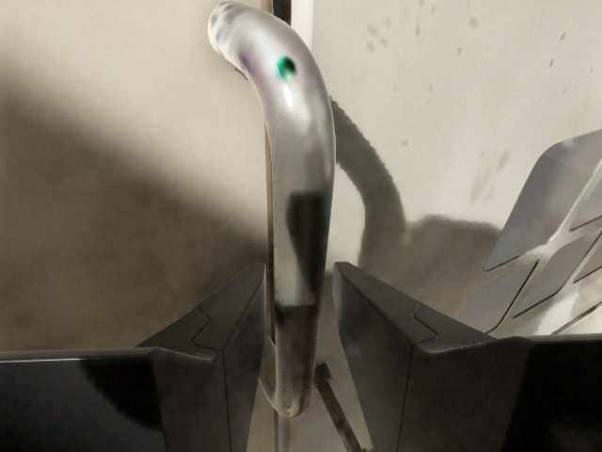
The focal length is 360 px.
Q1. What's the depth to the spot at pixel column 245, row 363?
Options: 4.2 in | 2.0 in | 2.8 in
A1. 2.8 in

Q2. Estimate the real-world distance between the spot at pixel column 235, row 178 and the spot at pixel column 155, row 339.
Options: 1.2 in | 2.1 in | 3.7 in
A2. 2.1 in

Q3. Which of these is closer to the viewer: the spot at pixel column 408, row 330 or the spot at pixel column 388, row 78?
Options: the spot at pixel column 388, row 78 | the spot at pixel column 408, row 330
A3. the spot at pixel column 408, row 330

